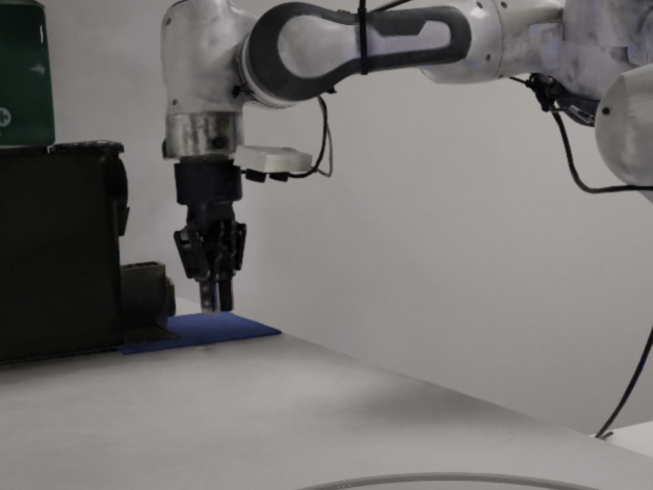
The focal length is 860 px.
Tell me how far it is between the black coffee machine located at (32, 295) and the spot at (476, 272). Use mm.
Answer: 1349 mm
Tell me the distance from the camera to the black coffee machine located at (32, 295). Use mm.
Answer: 981 mm
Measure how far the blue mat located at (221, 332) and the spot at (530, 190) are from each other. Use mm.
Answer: 1302 mm
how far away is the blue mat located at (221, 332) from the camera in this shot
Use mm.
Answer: 1088 mm
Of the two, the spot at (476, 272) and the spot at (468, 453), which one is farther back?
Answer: the spot at (476, 272)
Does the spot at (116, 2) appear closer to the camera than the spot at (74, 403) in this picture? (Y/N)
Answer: N
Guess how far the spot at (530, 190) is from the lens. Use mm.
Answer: 2188 mm
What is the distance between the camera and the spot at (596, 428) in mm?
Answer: 2301 mm
